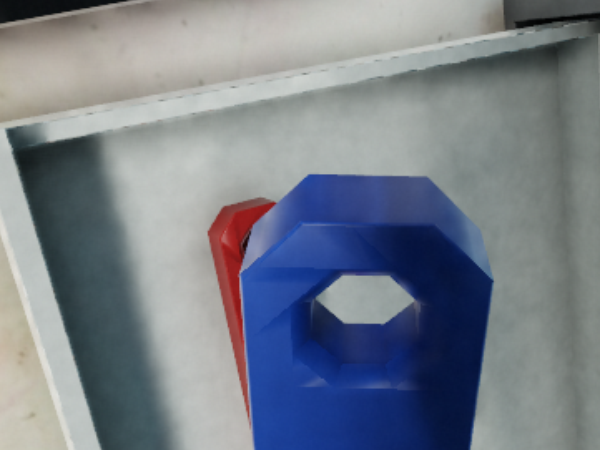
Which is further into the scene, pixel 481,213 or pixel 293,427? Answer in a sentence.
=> Pixel 481,213 is farther.
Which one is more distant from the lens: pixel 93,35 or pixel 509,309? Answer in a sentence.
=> Pixel 509,309 lies farther out.
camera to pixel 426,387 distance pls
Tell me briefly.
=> About 6.2 centimetres.
